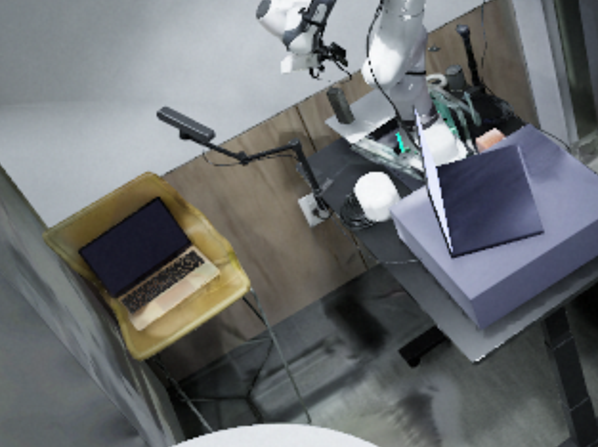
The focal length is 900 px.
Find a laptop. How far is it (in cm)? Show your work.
Pixel: (134, 272)
Opposite edges: (107, 292), (185, 235)
Size in the image = √((185 - 107)² + (292 - 235)²) = 97 px
Actual size ≈ 31.0 cm
Distance from the camera = focal length × actual size / size in the image = 900 × 31.0 / 97 = 287.6 cm
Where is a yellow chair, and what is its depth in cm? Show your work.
Pixel: (188, 316)
Opposite edges: (135, 359), (246, 274)
Size in the image = √((246 - 135)² + (359 - 274)²) = 140 px
Actual size ≈ 41.7 cm
Distance from the camera = focal length × actual size / size in the image = 900 × 41.7 / 140 = 268.1 cm
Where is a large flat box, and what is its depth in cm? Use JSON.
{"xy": [591, 226], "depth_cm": 220.3}
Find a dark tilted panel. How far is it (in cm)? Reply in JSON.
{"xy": [480, 197], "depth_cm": 235.0}
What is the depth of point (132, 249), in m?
2.961
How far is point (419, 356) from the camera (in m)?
3.320
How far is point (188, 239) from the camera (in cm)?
304.0
